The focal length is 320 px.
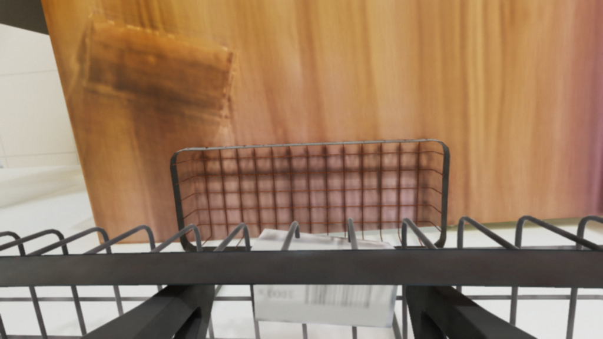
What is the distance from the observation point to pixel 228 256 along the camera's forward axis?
87mm

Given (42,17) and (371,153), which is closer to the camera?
(371,153)

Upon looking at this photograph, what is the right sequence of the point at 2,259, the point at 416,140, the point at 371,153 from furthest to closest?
the point at 371,153 → the point at 416,140 → the point at 2,259

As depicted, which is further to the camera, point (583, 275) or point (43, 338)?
point (43, 338)

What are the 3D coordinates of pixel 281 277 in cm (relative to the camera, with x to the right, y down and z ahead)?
(-0.5, 2.5, 7.6)

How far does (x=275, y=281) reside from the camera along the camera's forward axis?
74mm

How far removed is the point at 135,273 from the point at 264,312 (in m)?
0.060

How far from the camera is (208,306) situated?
10.8 centimetres

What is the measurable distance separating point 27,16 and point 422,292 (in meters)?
0.764

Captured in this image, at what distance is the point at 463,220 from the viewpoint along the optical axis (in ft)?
0.391

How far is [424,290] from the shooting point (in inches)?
3.78

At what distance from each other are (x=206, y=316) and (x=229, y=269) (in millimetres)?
37

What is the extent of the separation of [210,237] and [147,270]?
0.337 metres

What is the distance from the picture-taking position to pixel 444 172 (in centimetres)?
33.2

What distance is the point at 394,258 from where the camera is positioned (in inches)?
3.16

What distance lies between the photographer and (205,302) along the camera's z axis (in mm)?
105

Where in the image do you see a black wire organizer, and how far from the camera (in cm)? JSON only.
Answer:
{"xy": [274, 266], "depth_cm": 8.1}

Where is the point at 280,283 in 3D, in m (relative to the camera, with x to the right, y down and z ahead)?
(-0.005, 0.026, 0.073)
